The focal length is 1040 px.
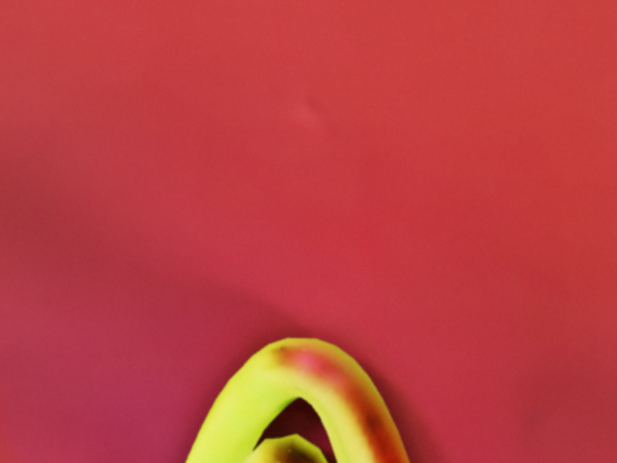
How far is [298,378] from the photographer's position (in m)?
0.112

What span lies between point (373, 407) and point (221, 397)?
0.057 ft

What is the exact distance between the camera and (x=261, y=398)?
0.374 feet

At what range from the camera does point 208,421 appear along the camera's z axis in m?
0.118

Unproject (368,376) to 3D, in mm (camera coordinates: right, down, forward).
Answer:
(7, 16, 114)

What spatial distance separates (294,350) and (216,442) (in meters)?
0.014

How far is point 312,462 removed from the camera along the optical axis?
0.116m

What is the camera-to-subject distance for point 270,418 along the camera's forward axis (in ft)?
0.382

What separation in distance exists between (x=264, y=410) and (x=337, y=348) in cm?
1.0

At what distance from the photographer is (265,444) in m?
0.117

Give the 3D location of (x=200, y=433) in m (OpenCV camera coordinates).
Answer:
(-0.012, 0.023, 0.118)

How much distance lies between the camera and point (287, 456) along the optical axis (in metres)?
0.115

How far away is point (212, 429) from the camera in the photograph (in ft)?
0.382

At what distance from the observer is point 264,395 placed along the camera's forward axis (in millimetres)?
114

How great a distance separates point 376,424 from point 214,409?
0.019m

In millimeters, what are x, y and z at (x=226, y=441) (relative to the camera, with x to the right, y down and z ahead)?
(-9, 23, 116)
